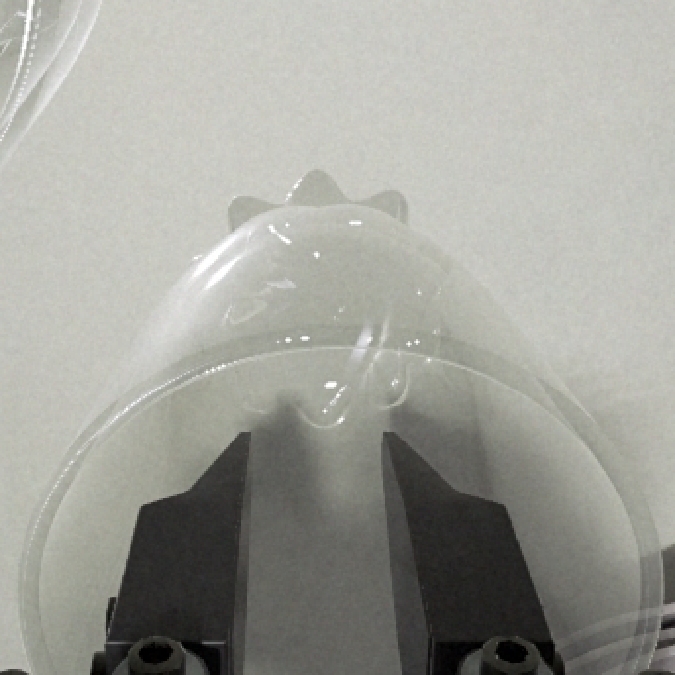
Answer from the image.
the spot at <415, 473> camera depth (metres):
0.137
the spot at <234, 601> depth value (metres):
0.105
the spot at <536, 617>–the spot at <519, 564> distance (metres):
0.009
estimated depth of the spot at <212, 550> (metres):
0.114
the spot at <536, 617> depth (from camera) (metres):
0.105
